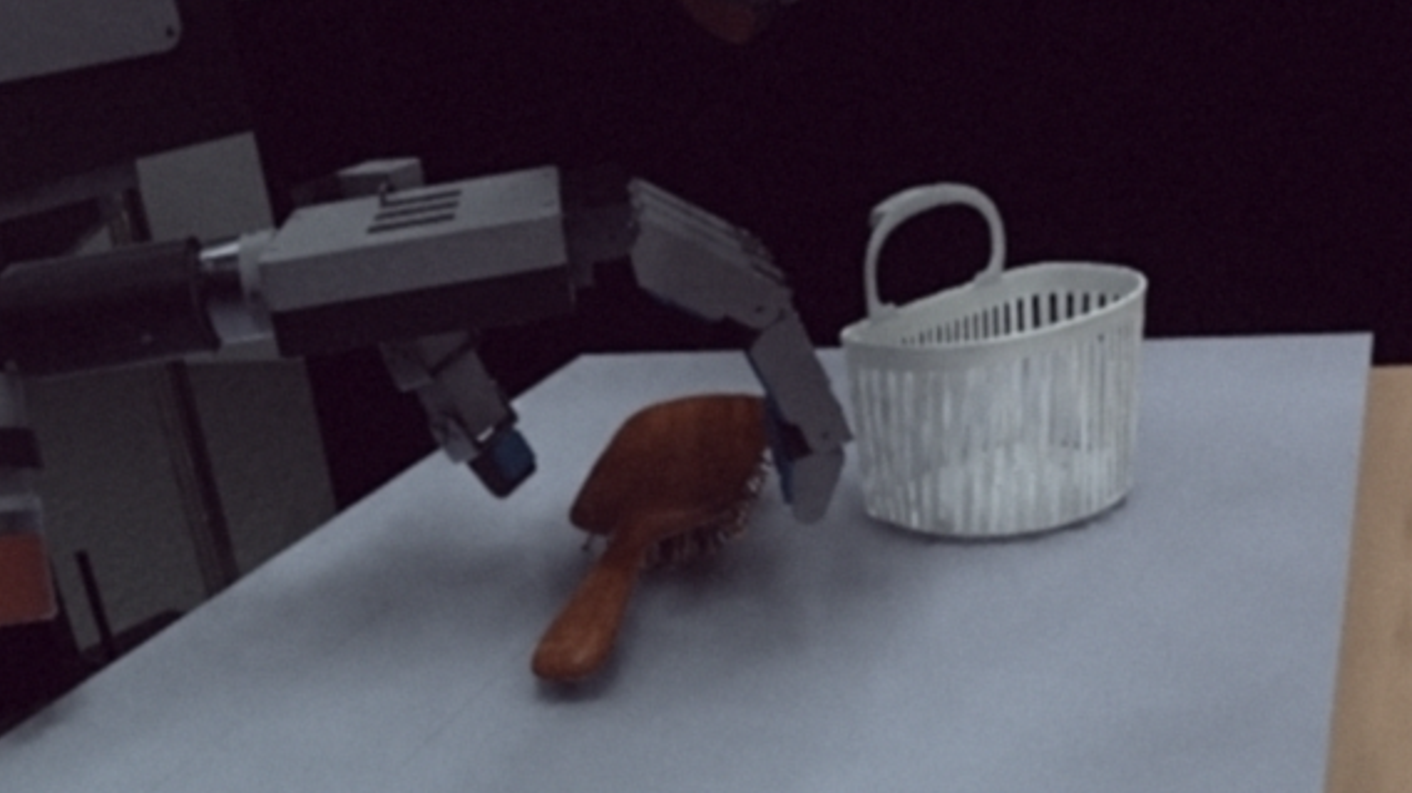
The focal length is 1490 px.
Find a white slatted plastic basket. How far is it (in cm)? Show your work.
Pixel: (950, 500)
Endpoints: (845, 353), (1138, 372)
Span in pixels = √((1138 - 845)² + (372 - 353)²) = 294 px
Physical span ≈ 12.6 cm
Distance from the camera = focal length × physical span / span in pixels = 1490 × 12.6 / 294 = 63.9 cm
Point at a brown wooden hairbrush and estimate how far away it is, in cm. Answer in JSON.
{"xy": [630, 488], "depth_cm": 67.5}
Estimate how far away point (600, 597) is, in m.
0.60
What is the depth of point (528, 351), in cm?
209.0
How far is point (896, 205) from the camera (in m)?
0.67
